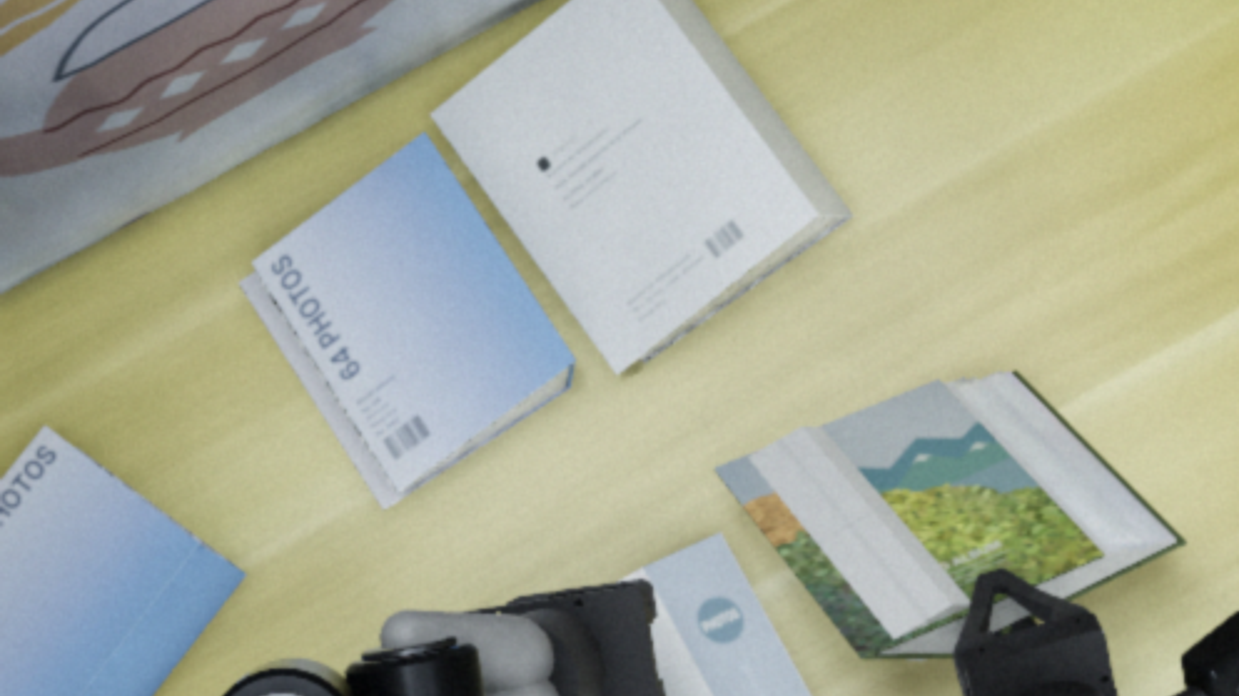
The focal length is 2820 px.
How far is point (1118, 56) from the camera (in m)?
1.587
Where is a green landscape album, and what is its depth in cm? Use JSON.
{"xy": [1020, 475], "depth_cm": 143.4}
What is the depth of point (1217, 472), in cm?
153.3
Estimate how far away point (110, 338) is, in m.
1.557
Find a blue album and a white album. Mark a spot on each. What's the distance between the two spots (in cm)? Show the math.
Blue album: pixel (472, 365), depth: about 151.5 cm
White album: pixel (649, 103), depth: about 154.0 cm
Difference in the image plane: about 17.0 cm
Depth difference = 154.0 - 151.5 = 2.5 cm
Total distance = sqrt(difference in the image plane^2 + depth difference^2) = sqrt(17.0^2 + 2.5^2) = 17.2 cm
